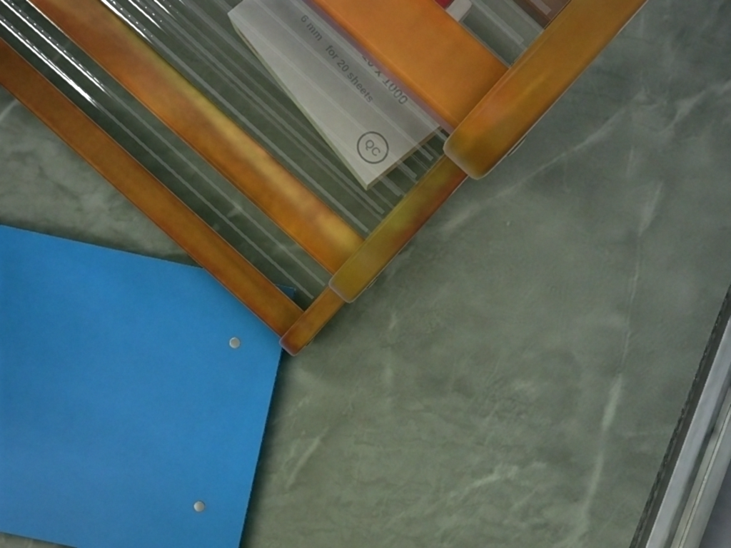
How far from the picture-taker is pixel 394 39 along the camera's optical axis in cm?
19.1

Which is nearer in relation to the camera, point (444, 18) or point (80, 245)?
point (444, 18)

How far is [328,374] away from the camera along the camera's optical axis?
19.15 inches

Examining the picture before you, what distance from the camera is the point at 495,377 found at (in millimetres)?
489

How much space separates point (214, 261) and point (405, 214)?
177 millimetres

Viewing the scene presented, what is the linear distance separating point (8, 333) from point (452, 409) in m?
0.244

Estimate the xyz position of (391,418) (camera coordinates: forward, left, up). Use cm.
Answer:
(48.7, -1.4, -8.0)

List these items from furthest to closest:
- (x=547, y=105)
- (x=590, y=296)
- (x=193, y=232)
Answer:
(x=590, y=296), (x=193, y=232), (x=547, y=105)

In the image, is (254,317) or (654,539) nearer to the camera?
(254,317)

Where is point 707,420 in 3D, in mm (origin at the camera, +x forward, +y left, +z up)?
(509, -199, -85)

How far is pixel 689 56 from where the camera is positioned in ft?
1.619

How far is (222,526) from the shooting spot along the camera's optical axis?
0.472m

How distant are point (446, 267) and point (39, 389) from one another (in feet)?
0.754

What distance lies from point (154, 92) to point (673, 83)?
1.002 ft

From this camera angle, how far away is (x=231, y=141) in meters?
0.325

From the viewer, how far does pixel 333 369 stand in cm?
48.6

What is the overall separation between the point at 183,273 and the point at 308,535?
16.0 cm

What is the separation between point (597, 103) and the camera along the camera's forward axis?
19.37 inches

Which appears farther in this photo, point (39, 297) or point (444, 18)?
point (39, 297)

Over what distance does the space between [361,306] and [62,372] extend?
16.5 cm

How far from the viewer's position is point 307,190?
0.326 metres

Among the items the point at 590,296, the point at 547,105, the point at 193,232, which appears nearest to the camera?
the point at 547,105

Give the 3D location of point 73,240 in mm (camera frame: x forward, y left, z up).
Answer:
(469, 156, 18)
